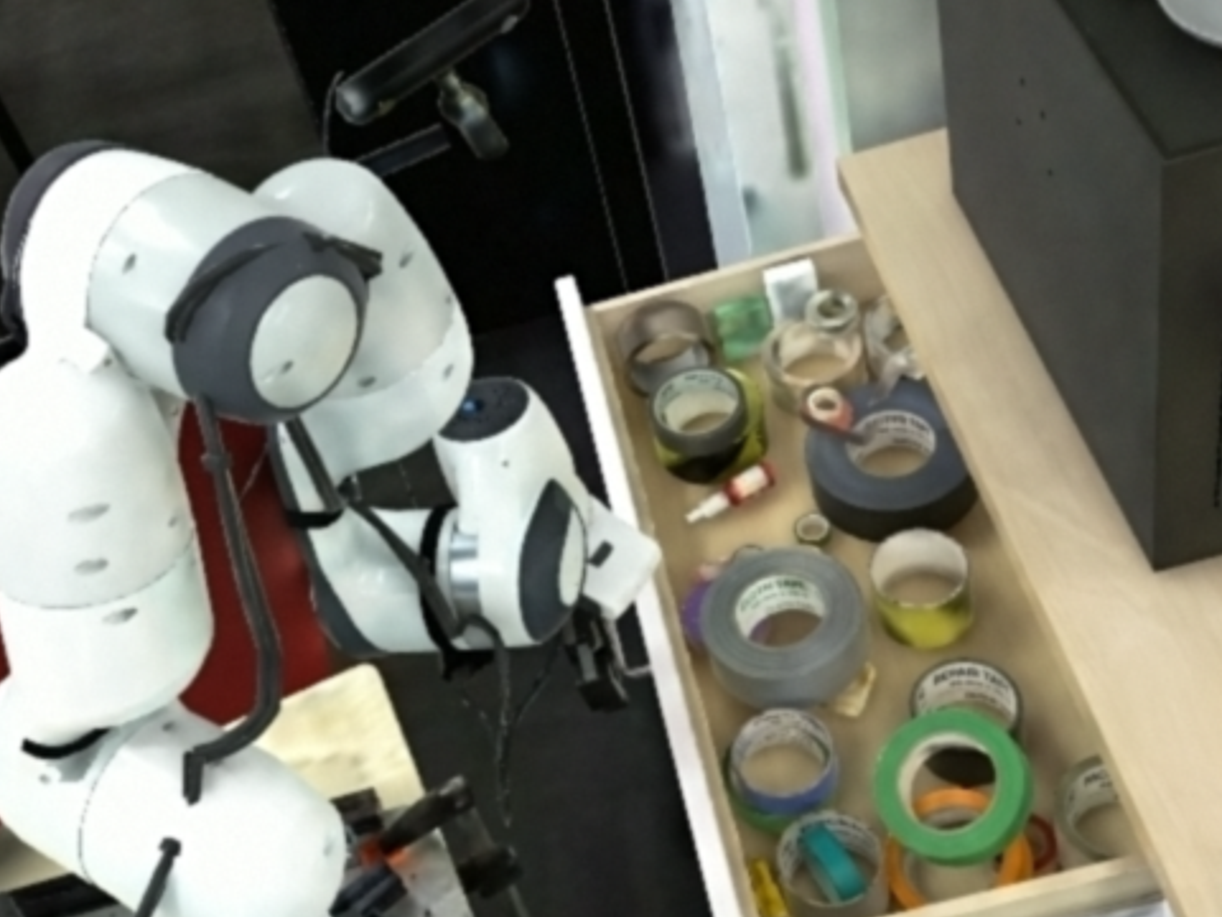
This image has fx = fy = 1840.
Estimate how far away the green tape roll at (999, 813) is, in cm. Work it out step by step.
Real span ≈ 11.9 cm
Edges: (896, 731), (1010, 845)
Apparent span = √((1010 - 896)² + (845 - 731)²) = 161 px
Distance from the camera = focal length · real span / apparent span = 1840 · 11.9 / 161 = 136.0 cm
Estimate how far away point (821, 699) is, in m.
1.51
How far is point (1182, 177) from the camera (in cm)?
110.5
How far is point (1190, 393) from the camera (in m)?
1.24
